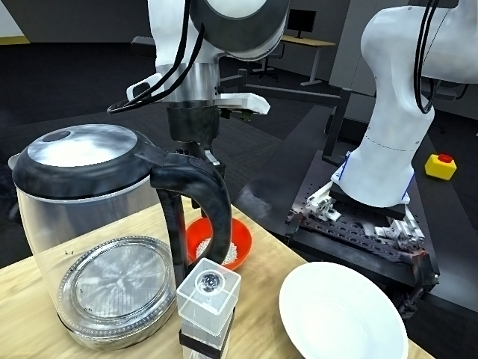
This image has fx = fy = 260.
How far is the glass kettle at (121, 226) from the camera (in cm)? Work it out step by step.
True span ≈ 19.0 cm
Edges: (36, 261), (225, 184)
Span in pixels = sqrt((225 - 36)^2 + (261 - 184)^2) = 204 px
Distance from the camera = focal length * true span / span in pixels = 260 * 19.0 / 204 = 24.2 cm
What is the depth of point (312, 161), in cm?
91.1
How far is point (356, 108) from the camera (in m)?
1.18
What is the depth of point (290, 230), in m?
0.57
